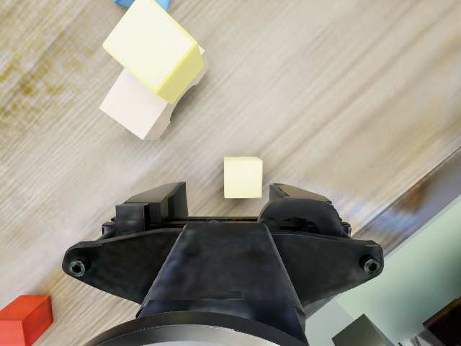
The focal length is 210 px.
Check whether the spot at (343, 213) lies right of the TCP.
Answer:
Yes
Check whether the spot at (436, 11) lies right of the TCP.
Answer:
Yes
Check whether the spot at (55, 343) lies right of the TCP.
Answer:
No
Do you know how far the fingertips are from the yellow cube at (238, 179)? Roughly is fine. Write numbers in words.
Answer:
Three centimetres
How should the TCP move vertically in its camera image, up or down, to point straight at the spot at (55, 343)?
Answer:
Down
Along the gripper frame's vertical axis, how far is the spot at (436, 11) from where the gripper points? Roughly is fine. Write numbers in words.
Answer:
Fourteen centimetres up
